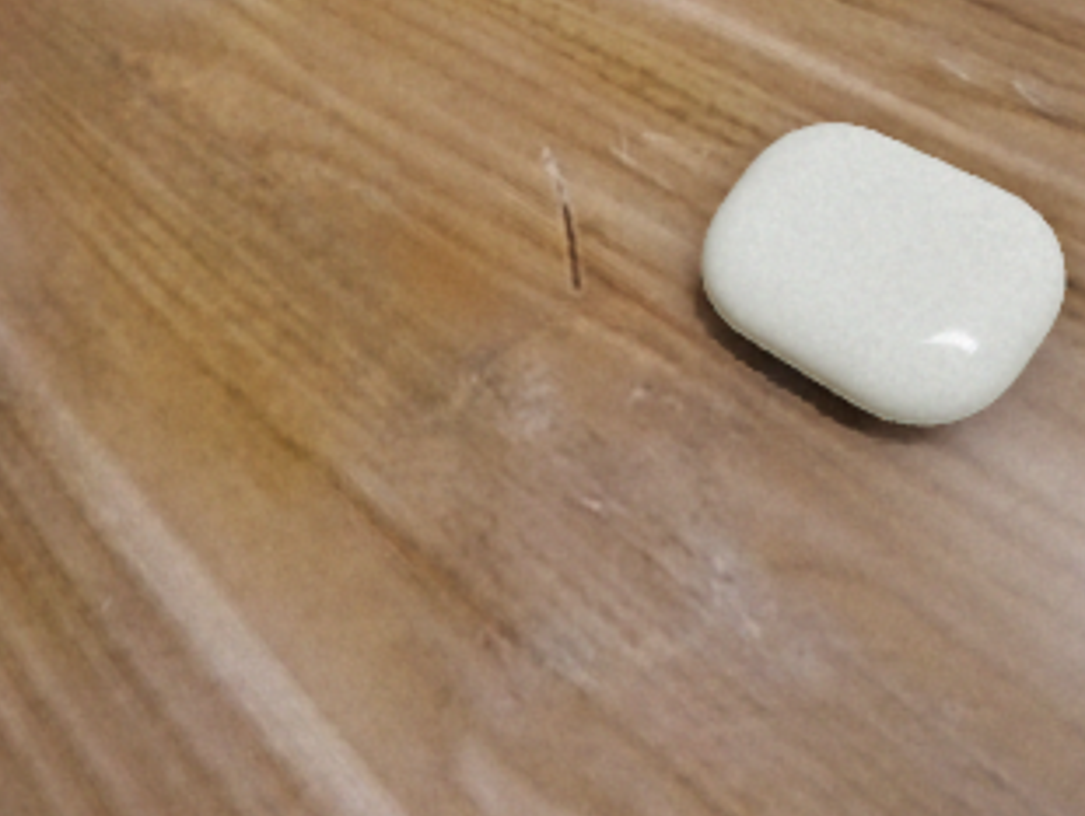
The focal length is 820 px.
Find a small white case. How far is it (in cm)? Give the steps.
Position in the image: (817, 250)
Edge pixels: (726, 196), (1035, 350)
Apparent span = √((1035 − 726)² + (350 − 196)²) = 345 px
True span ≈ 5.8 cm
Distance from the camera = focal length × true span ÷ apparent span = 820 × 5.8 ÷ 345 = 13.8 cm
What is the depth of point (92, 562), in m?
0.199
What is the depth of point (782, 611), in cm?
14.7
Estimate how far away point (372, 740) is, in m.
0.164
